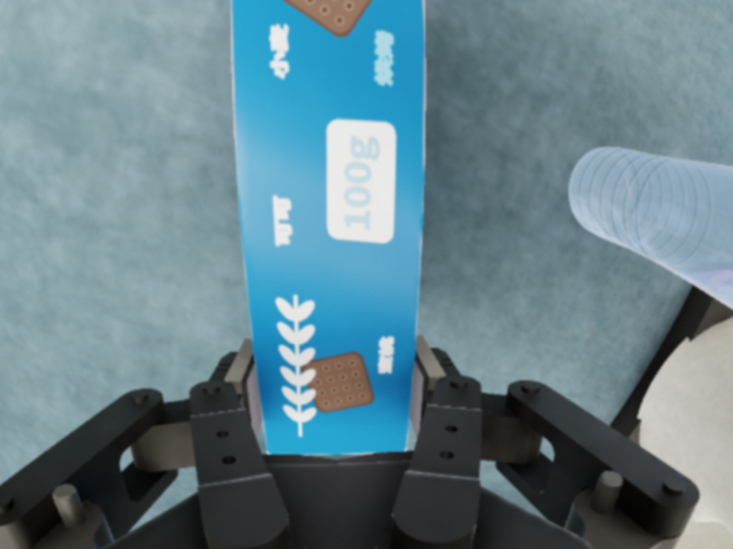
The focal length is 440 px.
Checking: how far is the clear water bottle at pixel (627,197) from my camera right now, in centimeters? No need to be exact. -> Estimated at 19 cm.
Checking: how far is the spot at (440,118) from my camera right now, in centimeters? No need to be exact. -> Estimated at 24 cm.
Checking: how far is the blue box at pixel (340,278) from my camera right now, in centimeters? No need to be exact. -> Estimated at 12 cm.
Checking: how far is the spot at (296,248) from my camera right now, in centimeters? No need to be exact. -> Estimated at 12 cm.
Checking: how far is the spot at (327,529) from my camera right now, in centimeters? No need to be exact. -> Estimated at 6 cm.
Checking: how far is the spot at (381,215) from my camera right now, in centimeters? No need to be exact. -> Estimated at 11 cm.
